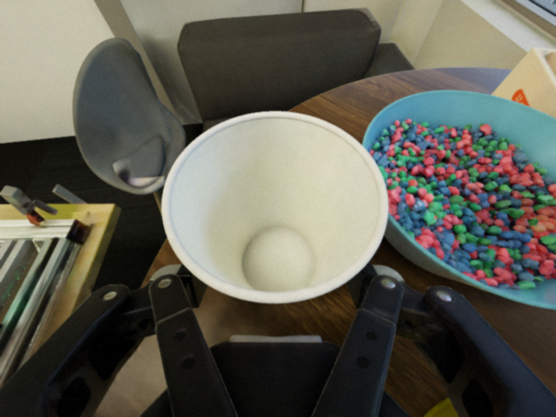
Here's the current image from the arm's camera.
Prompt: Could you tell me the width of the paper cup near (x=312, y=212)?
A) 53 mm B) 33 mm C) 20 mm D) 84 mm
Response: D

